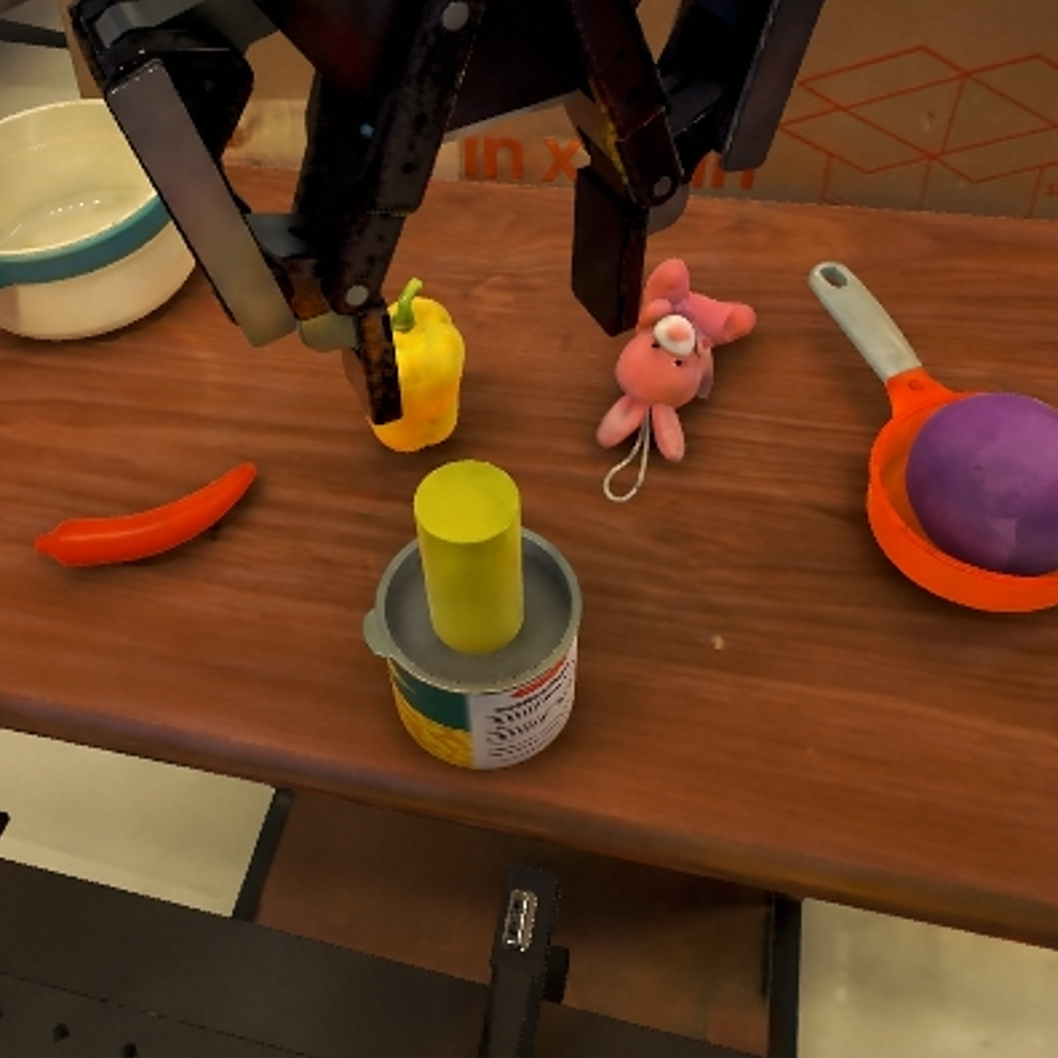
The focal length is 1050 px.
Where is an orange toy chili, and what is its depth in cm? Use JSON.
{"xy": [132, 535], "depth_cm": 41.7}
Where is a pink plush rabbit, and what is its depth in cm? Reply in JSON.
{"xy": [677, 340], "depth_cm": 43.0}
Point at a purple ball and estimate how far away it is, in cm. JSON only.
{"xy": [987, 474], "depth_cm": 35.1}
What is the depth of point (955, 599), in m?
0.373
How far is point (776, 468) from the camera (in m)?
0.429
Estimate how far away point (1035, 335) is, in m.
0.461
